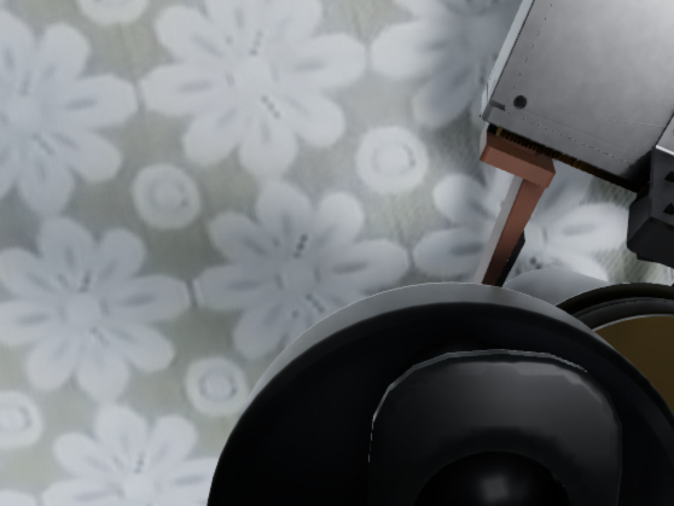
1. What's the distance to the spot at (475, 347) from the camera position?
Looks like 10.7 cm.
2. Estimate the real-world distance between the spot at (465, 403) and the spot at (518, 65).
~18.2 cm
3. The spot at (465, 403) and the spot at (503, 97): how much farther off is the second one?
16.2 cm behind.
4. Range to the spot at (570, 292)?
About 22.1 cm from the camera.
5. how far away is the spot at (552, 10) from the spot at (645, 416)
Somewhere around 15.7 cm.
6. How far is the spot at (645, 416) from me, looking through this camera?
Roughly 11.1 cm.
